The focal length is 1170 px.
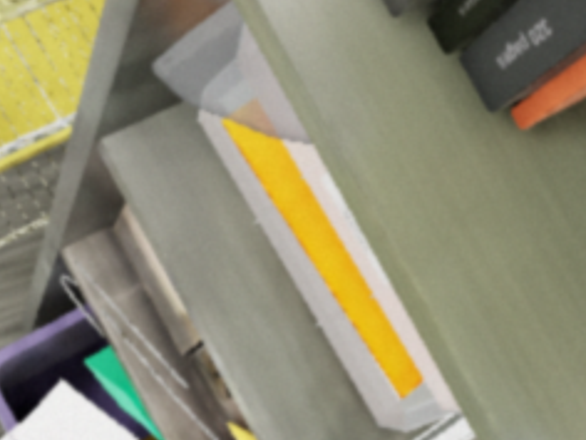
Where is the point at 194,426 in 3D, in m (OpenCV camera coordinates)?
(-0.103, 0.217, 1.236)

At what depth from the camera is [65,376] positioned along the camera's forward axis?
179.8 cm

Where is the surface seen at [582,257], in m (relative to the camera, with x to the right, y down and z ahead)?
(0.130, 0.017, 0.521)

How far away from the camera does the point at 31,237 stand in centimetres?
192.6

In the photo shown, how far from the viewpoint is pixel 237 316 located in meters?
0.87

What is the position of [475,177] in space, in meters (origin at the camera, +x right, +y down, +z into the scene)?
(0.081, -0.019, 0.516)

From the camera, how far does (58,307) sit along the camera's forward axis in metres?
1.70

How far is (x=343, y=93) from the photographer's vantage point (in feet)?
1.67

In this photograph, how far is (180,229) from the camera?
873mm

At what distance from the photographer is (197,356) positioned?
1.18 meters

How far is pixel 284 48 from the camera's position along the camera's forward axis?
507 mm

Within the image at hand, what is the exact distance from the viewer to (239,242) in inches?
34.74
